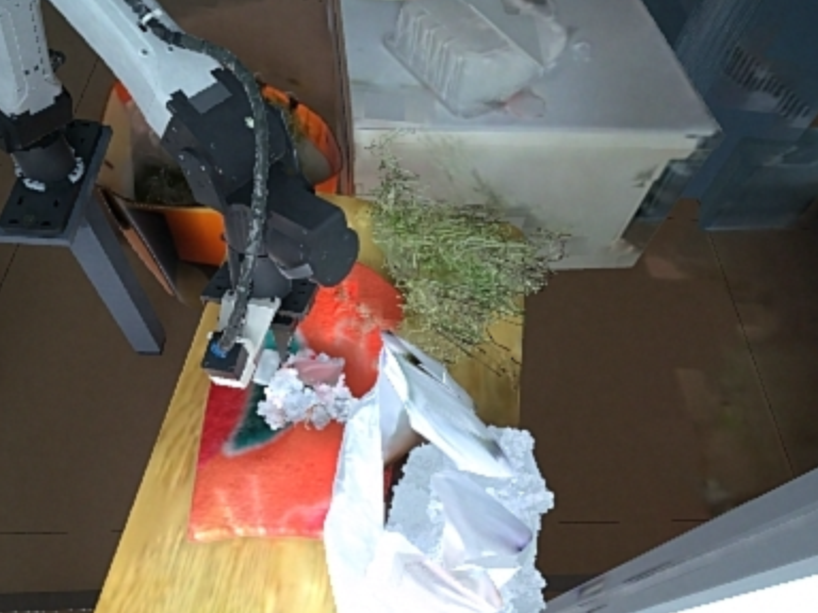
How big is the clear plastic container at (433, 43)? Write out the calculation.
True span ≈ 21.9 cm
Edges: (405, 2), (506, 95)
Span in pixels = sqrt((506 - 405)^2 + (95 - 2)^2) = 137 px
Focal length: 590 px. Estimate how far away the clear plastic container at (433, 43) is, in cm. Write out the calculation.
Distance from the camera = focal length * true span / span in pixels = 590 * 21.9 / 137 = 94.3 cm
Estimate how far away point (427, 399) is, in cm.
50.0
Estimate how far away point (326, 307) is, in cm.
73.5
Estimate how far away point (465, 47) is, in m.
0.917
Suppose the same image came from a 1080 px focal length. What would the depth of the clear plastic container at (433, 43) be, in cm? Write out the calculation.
Distance from the camera = focal length * true span / span in pixels = 1080 * 21.9 / 137 = 172.6 cm
